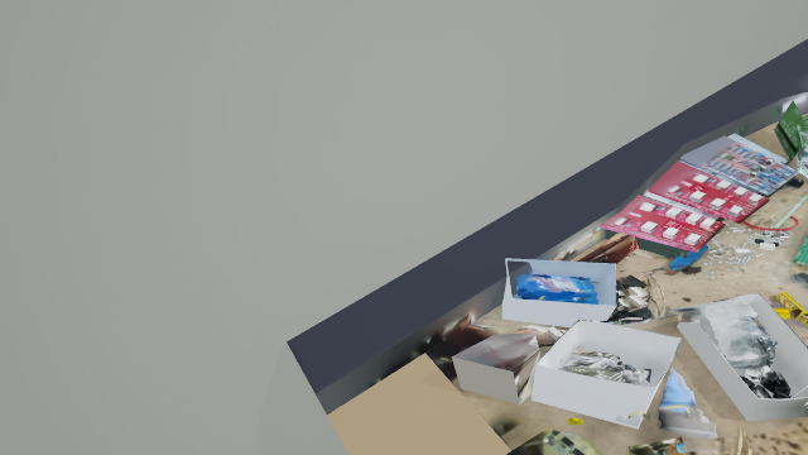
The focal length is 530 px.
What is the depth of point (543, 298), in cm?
91.7
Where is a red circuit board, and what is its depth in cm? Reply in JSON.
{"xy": [703, 183], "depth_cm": 107.9}
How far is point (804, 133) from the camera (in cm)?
109.5
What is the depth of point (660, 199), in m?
1.08
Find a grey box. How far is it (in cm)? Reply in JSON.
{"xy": [508, 376], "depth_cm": 77.9}
